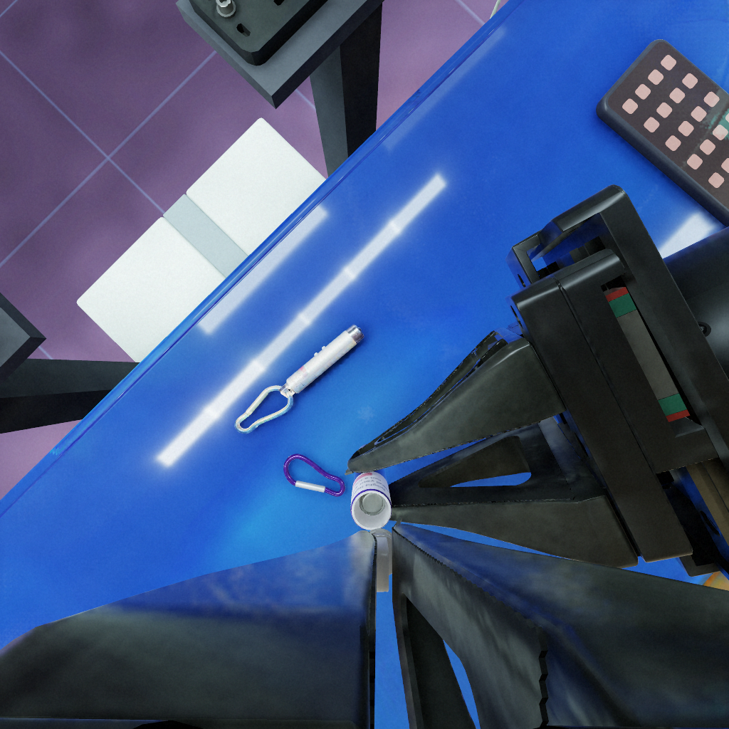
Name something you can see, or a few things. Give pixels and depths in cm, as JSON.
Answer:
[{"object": "purple carabiner clip", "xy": [288, 460], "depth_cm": 23.8}, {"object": "black rectangular slab", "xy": [646, 108], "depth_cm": 23.8}, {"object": "white keychain flashlight", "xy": [350, 334], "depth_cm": 23.1}]

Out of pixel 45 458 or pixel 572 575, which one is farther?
pixel 45 458

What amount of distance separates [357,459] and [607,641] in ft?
0.342

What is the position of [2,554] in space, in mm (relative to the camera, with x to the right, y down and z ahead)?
(-259, 136, 240)

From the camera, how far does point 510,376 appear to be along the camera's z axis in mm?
79

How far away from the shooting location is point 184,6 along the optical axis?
236mm

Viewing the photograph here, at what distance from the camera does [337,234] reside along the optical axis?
0.804 feet

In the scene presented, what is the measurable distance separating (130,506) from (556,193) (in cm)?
38.3

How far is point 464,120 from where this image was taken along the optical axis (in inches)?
9.71

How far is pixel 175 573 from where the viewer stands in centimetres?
24.0

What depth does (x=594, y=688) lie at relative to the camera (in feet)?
0.049

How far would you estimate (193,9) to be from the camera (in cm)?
23.4

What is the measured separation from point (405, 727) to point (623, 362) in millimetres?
310

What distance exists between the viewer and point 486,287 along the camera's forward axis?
24.4 cm

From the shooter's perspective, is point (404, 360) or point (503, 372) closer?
point (503, 372)

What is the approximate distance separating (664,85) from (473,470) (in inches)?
12.33

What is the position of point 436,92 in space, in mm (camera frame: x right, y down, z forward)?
(53, -201, 247)

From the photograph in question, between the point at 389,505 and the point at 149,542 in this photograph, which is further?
the point at 149,542
